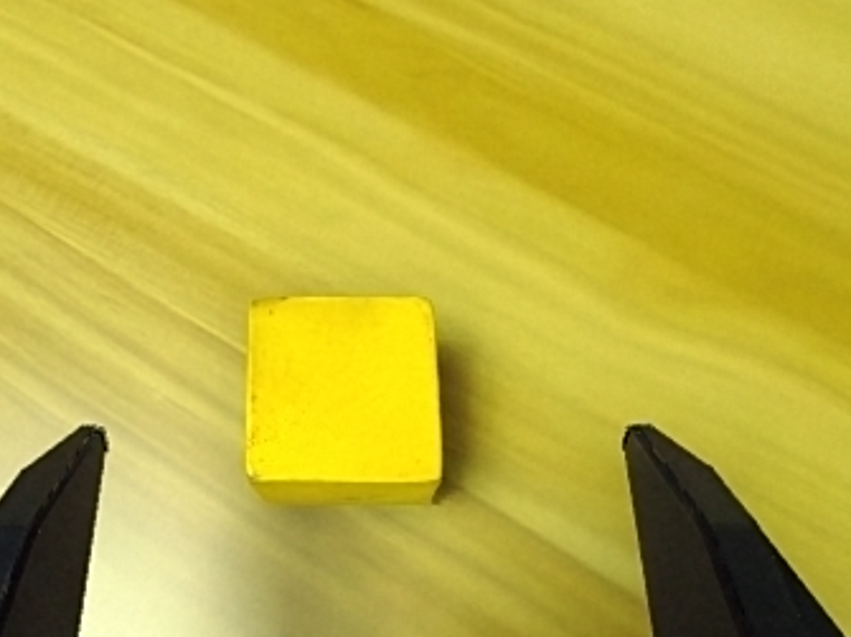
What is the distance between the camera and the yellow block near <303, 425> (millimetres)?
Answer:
172 millimetres
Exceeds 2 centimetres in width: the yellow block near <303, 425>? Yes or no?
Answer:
yes
